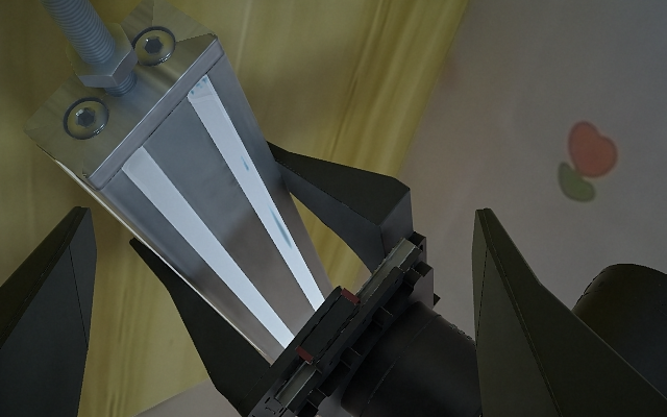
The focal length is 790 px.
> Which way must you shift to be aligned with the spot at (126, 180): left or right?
Left.
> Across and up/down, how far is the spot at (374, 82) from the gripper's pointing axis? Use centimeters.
4 cm to the right, 9 cm down.
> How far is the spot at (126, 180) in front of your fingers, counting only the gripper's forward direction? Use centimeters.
8 cm.
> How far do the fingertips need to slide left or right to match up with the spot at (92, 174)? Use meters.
0.06 m to the left.
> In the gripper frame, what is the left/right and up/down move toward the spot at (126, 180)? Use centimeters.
5 cm to the left, 2 cm down.
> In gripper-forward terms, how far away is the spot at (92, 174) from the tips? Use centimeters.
7 cm.
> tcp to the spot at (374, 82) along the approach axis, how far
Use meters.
0.34 m.
